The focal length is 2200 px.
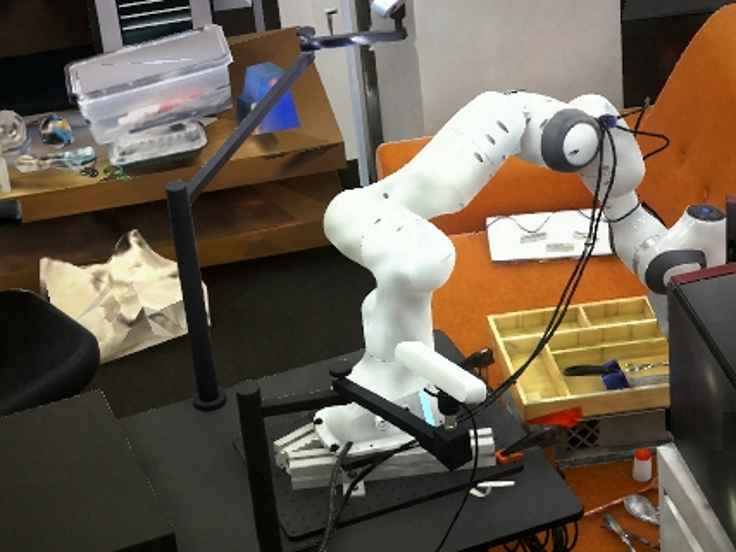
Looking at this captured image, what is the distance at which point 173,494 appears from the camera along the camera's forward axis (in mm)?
3590

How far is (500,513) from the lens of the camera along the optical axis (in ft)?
11.367

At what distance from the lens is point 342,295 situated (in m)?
5.452

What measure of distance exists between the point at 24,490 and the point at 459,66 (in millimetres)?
1757

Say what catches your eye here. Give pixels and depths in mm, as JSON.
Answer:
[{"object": "white board", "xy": [521, 232], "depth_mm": 4768}, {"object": "shaker", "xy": [642, 461], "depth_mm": 3976}, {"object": "silver soup spoon", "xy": [636, 502], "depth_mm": 3932}]

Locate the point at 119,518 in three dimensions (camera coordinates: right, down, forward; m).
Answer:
(-0.383, 0.374, 3.399)

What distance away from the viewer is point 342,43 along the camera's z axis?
157.06 inches

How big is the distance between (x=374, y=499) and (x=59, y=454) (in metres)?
0.517

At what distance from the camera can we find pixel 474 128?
11.245 ft

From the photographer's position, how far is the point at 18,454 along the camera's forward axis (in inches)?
140.59

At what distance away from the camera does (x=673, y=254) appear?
3.736m

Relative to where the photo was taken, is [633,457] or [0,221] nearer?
[633,457]

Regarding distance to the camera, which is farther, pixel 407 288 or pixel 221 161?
pixel 221 161

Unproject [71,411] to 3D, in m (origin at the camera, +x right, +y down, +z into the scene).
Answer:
(-0.493, 0.225, 3.662)

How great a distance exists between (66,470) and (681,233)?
111.2cm

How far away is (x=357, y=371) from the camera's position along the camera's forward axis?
3.546m

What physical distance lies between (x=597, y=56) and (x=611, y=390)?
1.172 metres

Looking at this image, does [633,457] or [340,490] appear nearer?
[340,490]
